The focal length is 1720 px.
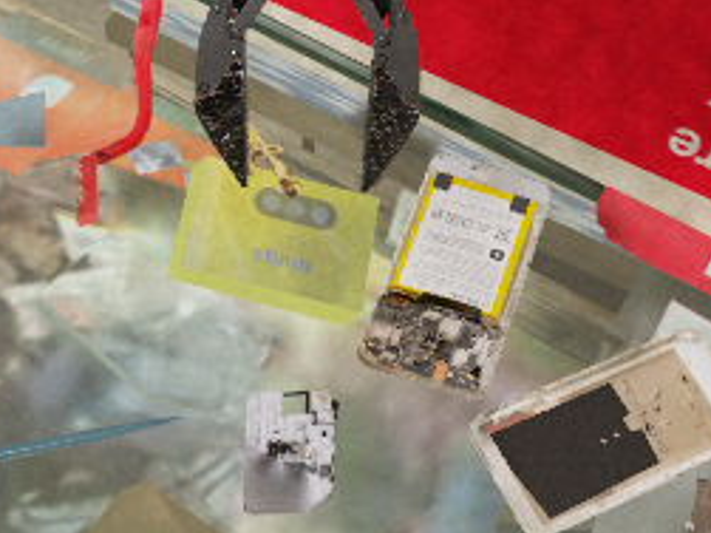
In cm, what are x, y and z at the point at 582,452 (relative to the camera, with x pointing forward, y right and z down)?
(96.0, 12.7, 10.4)

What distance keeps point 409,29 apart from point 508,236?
0.625 feet

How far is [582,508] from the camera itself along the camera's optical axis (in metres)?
0.941

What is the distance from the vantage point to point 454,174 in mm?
1050

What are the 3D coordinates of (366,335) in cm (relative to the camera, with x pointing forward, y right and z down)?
(98.7, 0.7, 4.0)

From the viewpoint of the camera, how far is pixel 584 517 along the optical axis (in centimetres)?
93.2

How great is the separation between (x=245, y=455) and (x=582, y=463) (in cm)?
18.7

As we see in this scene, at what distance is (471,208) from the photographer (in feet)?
3.399

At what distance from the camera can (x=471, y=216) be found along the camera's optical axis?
1.033 metres

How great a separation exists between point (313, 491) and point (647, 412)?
0.197m

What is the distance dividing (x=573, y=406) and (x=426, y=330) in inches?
3.74

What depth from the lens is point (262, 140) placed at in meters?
1.062

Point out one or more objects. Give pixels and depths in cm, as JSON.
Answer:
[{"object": "phone back cover", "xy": [567, 469], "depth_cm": 95.4}, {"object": "grey phone component", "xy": [284, 443], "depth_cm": 95.0}, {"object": "red wire brush", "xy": [143, 120], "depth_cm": 105.1}, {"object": "open white phone", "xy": [468, 267], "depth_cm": 101.3}]

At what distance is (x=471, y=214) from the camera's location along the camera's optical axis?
3.391ft

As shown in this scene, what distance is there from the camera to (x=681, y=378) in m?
0.989
